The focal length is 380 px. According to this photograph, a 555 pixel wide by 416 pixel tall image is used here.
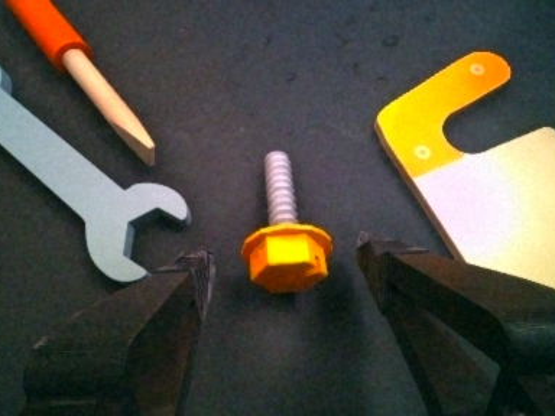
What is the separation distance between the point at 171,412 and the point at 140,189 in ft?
0.31

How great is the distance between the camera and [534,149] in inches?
6.88

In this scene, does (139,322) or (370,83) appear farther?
(370,83)

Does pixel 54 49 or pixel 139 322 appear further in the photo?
pixel 54 49

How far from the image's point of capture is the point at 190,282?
0.370 ft

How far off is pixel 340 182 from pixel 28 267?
143 millimetres

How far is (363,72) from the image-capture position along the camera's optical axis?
0.648 ft

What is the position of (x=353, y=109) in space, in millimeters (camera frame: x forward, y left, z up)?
(189, -37, 49)

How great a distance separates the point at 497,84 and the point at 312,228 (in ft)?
0.41

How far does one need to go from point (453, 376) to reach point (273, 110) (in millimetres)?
135

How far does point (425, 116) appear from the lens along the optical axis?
0.18m

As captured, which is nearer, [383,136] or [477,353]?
[477,353]

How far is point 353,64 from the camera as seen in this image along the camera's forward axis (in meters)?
0.20

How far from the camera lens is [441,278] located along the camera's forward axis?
9.4 cm

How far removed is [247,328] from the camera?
148 millimetres

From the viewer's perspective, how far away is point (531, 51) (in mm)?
204

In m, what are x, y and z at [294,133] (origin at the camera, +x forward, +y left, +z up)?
(0.183, -0.008, 0.036)
